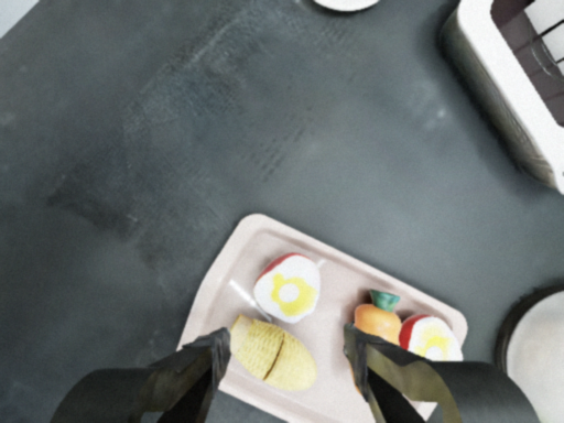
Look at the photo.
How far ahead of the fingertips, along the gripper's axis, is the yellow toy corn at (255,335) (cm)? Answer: 4.1 centimetres.
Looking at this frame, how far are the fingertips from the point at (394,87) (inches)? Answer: 8.4 inches.
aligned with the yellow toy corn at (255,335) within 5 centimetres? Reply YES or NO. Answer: YES.
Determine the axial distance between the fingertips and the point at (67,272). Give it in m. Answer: 0.064 metres.
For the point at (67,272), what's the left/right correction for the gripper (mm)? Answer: Left 189 millimetres.
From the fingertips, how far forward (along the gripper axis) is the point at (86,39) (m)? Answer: 0.045 metres.
